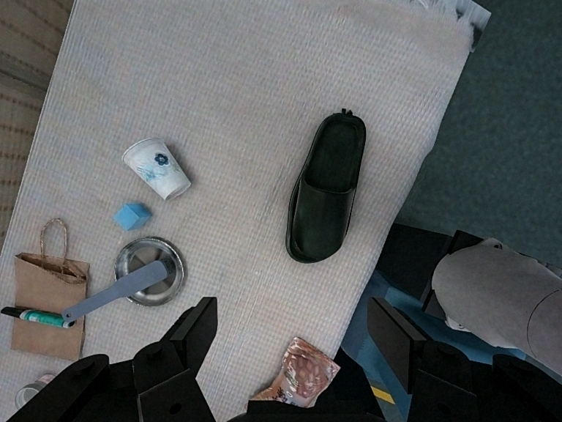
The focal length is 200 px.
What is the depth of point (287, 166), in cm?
38.4
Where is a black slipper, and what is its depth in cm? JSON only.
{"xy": [320, 217], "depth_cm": 31.6}
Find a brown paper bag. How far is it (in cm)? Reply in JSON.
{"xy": [60, 291], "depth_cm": 40.0}
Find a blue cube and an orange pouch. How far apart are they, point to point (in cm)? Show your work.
Blue cube: at (140, 216), depth: about 36.4 cm
Orange pouch: at (304, 365), depth: about 38.5 cm
Offset across the image: about 41.4 cm
Depth offset = 38.5 - 36.4 = 2.1 cm
Distance = sqrt(offset across the image^2 + depth offset^2) = sqrt(41.4^2 + 2.1^2) = 41.5 cm
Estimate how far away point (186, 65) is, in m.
0.377
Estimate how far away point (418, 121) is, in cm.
37.3
